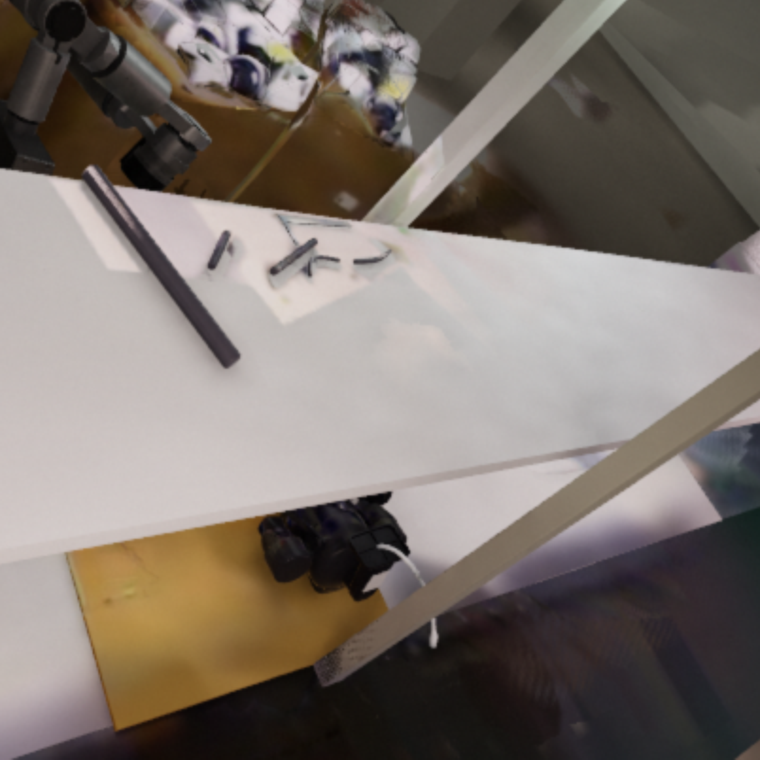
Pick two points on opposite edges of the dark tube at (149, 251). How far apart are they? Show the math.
Real size ≈ 23.0 cm
Endpoints: (86, 166), (234, 364)
Apparent size = sqrt((234 - 86)^2 + (364 - 166)^2) = 247 px
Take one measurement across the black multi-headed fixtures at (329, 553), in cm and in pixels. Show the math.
Real size ≈ 19.3 cm
Endpoints: (268, 568), (406, 536)
Apparent size = sqrt((406 - 268)^2 + (568 - 536)^2) = 142 px
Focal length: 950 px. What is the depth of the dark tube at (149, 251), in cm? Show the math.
Distance from the camera = focal length * real size / apparent size = 950 * 23.0 / 247 = 88.5 cm
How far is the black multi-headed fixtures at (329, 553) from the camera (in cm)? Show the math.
Distance from the camera = focal length * real size / apparent size = 950 * 19.3 / 142 = 129.1 cm
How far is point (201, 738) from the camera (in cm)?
113.0
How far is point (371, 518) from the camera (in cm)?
140.4
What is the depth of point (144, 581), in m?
1.210
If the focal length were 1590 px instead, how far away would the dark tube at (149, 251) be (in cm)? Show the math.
Distance from the camera = focal length * real size / apparent size = 1590 * 23.0 / 247 = 148.1 cm
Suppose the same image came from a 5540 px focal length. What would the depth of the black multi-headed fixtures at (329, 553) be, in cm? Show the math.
Distance from the camera = focal length * real size / apparent size = 5540 * 19.3 / 142 = 753.0 cm
